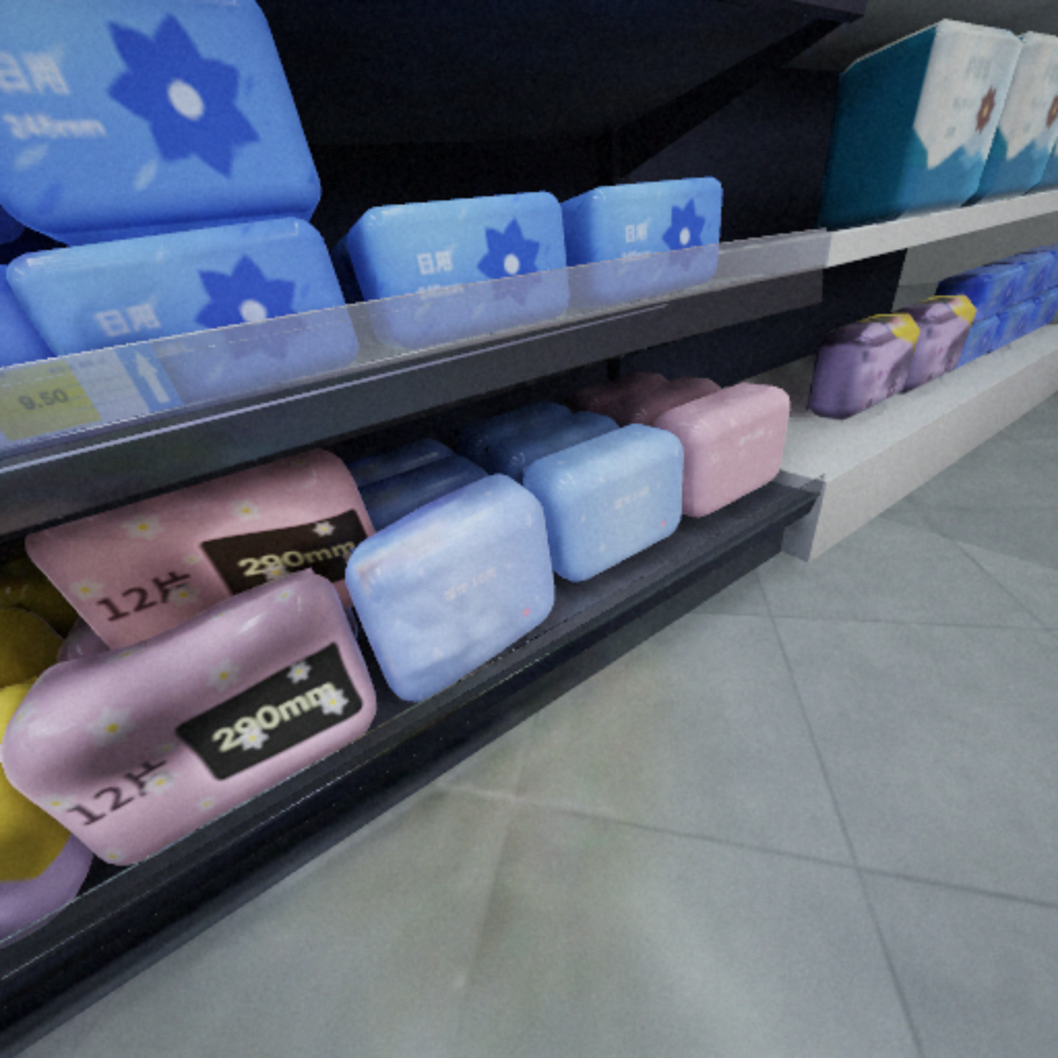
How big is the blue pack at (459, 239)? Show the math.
Real size ≈ 17.4 cm
Endpoints: (349, 258), (561, 222)
Size in pixels = √((561 − 349)² + (258 − 222)²) = 215 px
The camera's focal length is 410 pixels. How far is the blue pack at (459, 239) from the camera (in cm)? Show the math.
Depth = focal length × real size / size in pixels = 410 × 17.4 / 215 = 33.2 cm
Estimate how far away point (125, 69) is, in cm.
20.9
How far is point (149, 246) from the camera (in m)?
0.232
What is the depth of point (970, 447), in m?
0.883
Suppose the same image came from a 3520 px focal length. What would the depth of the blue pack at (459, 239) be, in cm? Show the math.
Depth = focal length × real size / size in pixels = 3520 × 17.4 / 215 = 284.9 cm
